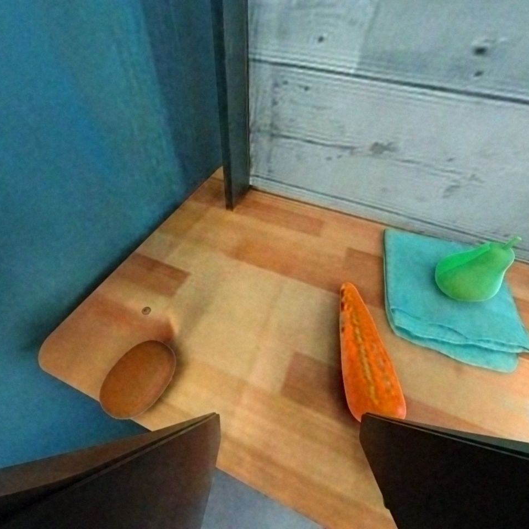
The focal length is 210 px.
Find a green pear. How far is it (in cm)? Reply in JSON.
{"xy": [464, 279], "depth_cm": 15.9}
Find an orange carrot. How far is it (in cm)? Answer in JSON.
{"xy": [373, 393], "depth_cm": 11.6}
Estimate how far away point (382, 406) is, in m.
0.112
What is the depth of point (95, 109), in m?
0.145
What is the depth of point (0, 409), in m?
0.154
